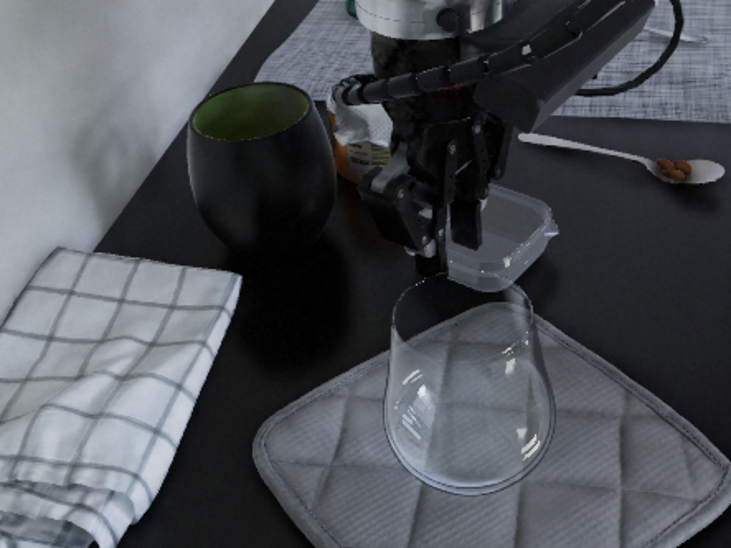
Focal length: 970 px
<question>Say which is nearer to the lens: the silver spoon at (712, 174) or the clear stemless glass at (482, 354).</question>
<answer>The clear stemless glass.</answer>
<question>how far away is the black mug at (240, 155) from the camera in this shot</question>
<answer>Approx. 64.5 centimeters.</answer>
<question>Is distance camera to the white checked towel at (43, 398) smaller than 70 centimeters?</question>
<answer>Yes.</answer>
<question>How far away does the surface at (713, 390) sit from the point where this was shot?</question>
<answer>Approx. 57.5 centimeters.</answer>
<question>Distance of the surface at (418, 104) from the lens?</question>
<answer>Approx. 54.1 centimeters.</answer>
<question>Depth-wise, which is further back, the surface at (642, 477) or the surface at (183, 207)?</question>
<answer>The surface at (183, 207).</answer>
